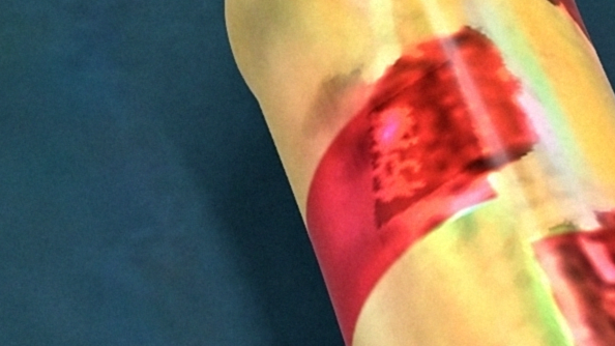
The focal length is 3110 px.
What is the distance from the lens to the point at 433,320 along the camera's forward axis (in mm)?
480

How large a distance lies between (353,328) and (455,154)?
33 mm

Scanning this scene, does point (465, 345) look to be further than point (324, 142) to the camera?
No

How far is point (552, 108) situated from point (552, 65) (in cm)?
1.2

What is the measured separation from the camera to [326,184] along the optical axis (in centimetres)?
51.5

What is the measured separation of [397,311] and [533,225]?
0.084 ft

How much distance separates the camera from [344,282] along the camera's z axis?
505mm

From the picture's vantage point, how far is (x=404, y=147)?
502 mm

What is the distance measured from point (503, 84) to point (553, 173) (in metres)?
0.02

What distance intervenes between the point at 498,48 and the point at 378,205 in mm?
35

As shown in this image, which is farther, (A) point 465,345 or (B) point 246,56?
(B) point 246,56

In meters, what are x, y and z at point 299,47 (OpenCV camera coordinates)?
(-0.001, -0.021, 0.530)

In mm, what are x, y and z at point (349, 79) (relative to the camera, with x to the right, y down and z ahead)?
(7, -16, 517)

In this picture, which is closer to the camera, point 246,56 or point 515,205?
point 515,205

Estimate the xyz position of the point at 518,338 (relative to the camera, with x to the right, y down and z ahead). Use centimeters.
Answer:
(3.2, 2.5, 46.9)

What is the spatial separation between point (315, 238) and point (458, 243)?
43 mm

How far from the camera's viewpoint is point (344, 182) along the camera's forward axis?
0.51 m

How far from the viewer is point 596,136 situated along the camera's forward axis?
1.648 feet

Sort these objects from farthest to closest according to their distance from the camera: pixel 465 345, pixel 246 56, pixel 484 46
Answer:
1. pixel 246 56
2. pixel 484 46
3. pixel 465 345

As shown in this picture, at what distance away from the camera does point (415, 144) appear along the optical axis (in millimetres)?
501

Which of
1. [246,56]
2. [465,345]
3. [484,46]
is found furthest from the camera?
[246,56]

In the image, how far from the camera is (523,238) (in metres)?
0.48

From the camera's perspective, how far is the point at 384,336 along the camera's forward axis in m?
0.49
